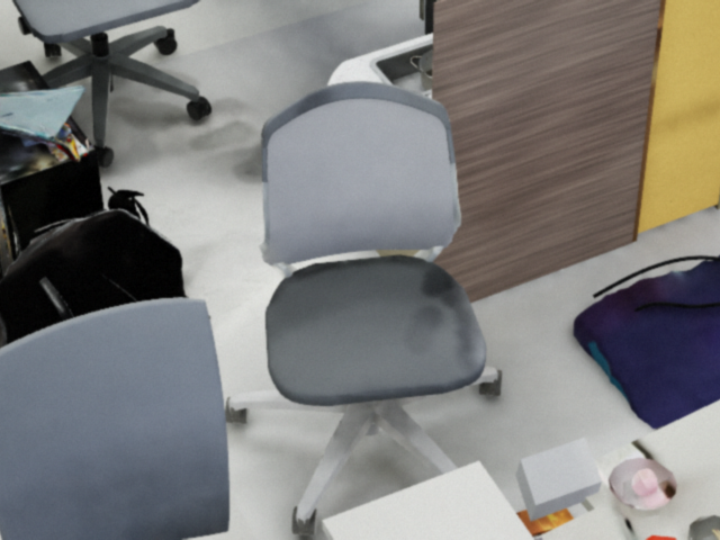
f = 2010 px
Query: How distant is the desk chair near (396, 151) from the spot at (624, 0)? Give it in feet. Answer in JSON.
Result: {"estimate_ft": 2.3}
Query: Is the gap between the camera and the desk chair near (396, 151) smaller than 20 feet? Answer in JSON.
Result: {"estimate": true}
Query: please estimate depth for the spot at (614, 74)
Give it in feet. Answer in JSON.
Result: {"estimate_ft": 15.9}
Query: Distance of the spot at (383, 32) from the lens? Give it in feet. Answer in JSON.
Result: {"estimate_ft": 19.6}
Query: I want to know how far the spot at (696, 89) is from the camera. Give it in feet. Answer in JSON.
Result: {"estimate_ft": 16.5}
